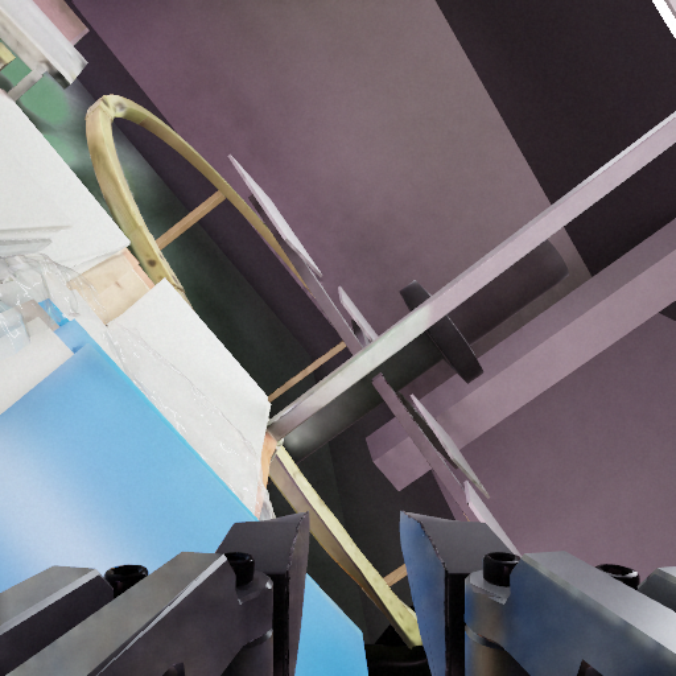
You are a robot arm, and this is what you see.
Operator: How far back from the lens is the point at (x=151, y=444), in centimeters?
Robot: 42.1
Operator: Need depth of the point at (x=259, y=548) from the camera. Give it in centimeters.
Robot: 9.2
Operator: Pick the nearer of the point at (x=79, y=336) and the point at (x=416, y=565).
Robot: point at (x=416, y=565)
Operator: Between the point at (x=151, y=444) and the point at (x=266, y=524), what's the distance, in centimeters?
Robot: 34.1
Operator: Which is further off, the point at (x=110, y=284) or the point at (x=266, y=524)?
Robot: point at (x=110, y=284)
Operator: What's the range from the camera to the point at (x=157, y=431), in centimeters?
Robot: 44.2
